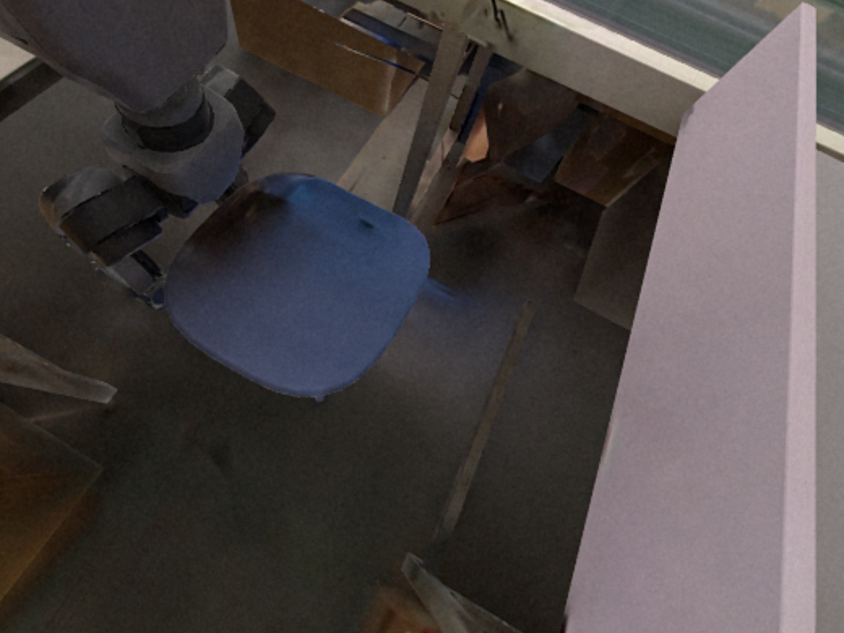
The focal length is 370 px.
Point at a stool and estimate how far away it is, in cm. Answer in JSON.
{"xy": [325, 312], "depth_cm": 63.5}
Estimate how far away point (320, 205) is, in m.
0.717
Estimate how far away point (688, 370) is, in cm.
28.4
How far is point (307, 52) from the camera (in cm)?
137.2
